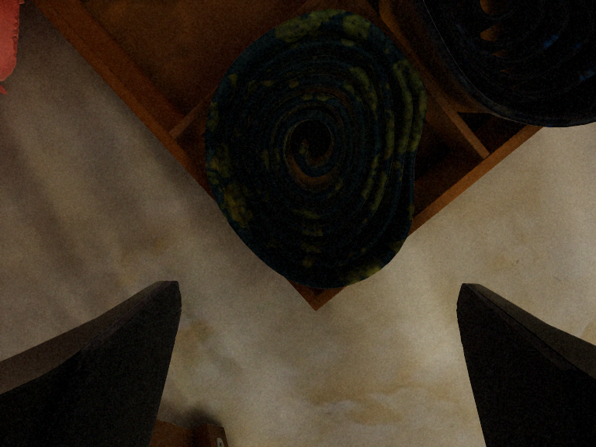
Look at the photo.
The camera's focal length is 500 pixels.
Query: Compare the spot at column 140, row 348 with the spot at column 535, row 275: which one is closer to the camera? Tell me briefly.
Result: Closer: the spot at column 140, row 348
Query: Which has the larger depth value, the spot at column 355, row 334 or the spot at column 235, row 94? Tell me briefly.
Result: The spot at column 355, row 334, by depth.
Query: Tell me which of the spot at column 494, row 135 and the spot at column 335, row 325 sits nearer to the lens. Tell me briefly.
Result: The spot at column 494, row 135, I think.
Query: Straight-line distance, the spot at column 335, row 325 to the spot at column 453, row 261? Tell me briefly.
Result: About 6.7 cm, straight-line.
Query: Between the spot at column 235, row 94 and the spot at column 355, row 334, what's the distance? Tell me briefly.
Result: They're about 14.0 cm apart.
Query: If I drew a straight line from the spot at column 494, row 135 to the spot at column 140, row 348, how long would it be? Tell me briefly.
Result: ~15.6 cm
